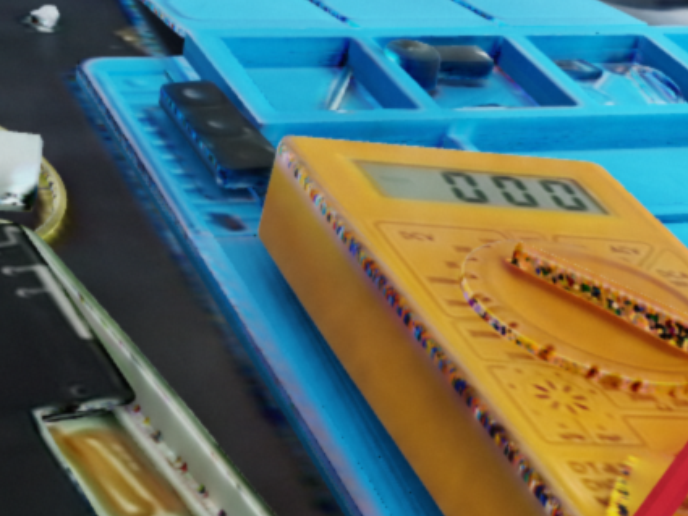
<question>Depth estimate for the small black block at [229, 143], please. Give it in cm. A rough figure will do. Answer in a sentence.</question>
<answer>In this image, the depth of the small black block at [229, 143] is roughly 35 centimetres.</answer>
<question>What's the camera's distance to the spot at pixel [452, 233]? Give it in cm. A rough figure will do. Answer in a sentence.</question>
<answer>The spot at pixel [452, 233] has a depth from the camera of 30 centimetres.</answer>
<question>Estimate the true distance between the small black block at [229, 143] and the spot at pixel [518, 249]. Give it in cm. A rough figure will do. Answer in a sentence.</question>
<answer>The actual distance between the small black block at [229, 143] and the spot at pixel [518, 249] is close to 9 centimetres.</answer>
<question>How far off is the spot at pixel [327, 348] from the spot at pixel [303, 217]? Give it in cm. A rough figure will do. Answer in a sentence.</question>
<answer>The spot at pixel [303, 217] and the spot at pixel [327, 348] sit about 2 centimetres from each other.</answer>
